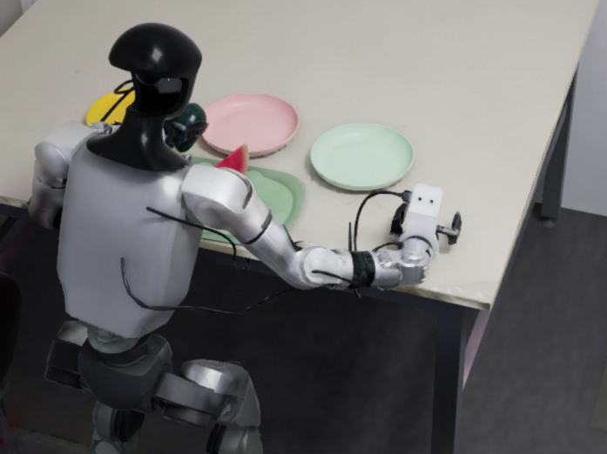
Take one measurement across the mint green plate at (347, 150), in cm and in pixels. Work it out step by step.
True size ≈ 19.2 cm
Opposite edges: (310, 156), (413, 156)
Apparent size = 413 - 310 = 103 px
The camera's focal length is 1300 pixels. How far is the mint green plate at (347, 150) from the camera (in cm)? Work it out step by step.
Depth = focal length · true size / apparent size = 1300 · 19.2 / 103 = 242.3 cm
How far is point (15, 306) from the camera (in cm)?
236.5
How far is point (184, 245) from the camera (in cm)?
199.2
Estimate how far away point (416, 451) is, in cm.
287.8
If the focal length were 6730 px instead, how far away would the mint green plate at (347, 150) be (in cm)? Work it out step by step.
Depth = focal length · true size / apparent size = 6730 · 19.2 / 103 = 1254.5 cm
